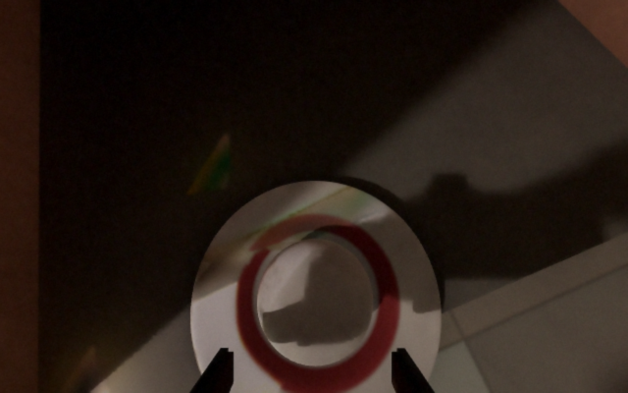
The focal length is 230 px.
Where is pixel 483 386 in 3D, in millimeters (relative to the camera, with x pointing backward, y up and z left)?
(-180, -148, -132)

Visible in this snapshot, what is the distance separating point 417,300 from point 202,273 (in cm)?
15.1

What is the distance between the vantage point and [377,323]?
16.5 cm

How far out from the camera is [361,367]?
15.2 centimetres

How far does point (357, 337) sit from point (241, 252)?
0.315 ft

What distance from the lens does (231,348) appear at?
15.1 cm

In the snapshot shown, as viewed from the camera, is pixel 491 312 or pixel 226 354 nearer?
pixel 226 354

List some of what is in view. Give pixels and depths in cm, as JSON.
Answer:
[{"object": "small white bowl", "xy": [313, 277], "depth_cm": 13.5}]

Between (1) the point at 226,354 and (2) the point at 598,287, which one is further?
(2) the point at 598,287

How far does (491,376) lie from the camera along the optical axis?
182 millimetres

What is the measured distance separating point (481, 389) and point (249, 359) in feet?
0.59

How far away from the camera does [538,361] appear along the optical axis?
185 mm

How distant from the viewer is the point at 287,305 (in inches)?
5.11

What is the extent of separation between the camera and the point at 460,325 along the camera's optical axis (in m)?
0.19

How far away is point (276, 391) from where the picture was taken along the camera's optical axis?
5.70 inches

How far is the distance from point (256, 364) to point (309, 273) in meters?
0.07

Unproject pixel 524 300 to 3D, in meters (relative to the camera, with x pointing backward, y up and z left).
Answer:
(-0.199, -0.090, -0.182)

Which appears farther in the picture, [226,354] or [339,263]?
[339,263]
